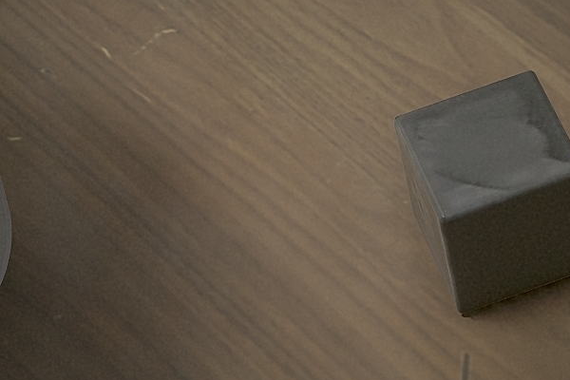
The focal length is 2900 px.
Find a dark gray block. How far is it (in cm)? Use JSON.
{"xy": [477, 183], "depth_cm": 100.0}
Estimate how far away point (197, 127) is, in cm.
111.3
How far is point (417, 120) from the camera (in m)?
1.024
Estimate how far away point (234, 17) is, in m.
1.149
